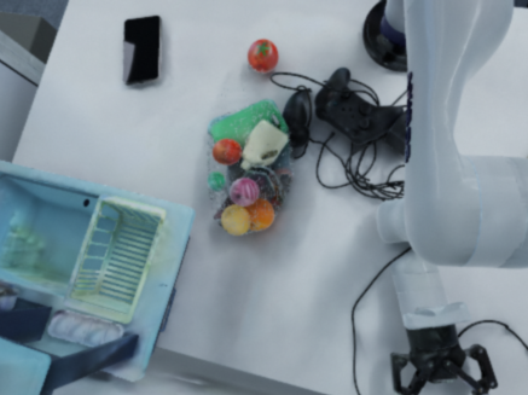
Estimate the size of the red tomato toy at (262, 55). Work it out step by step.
Real span ≈ 6.0 cm
Opposite edges: (252, 67), (274, 44)
Span in the image = √((274 - 252)² + (67 - 44)²) = 32 px
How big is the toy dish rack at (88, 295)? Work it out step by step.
Real span ≈ 18.8 cm
Opposite edges: (96, 315), (134, 200)
Span in the image = √((134 - 96)² + (315 - 200)²) = 121 px
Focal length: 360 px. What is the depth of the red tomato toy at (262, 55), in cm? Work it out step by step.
Depth = focal length × real span / span in the image = 360 × 6.0 / 32 = 67.5 cm
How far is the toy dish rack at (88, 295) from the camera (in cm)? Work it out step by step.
Depth = focal length × real span / span in the image = 360 × 18.8 / 121 = 55.9 cm
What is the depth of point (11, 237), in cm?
69.4
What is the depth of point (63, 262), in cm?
69.7
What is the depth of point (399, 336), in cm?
60.8
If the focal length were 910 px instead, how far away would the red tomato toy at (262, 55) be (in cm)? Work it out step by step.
Depth = focal length × real span / span in the image = 910 × 6.0 / 32 = 170.6 cm
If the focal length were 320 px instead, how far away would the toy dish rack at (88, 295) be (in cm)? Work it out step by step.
Depth = focal length × real span / span in the image = 320 × 18.8 / 121 = 49.7 cm
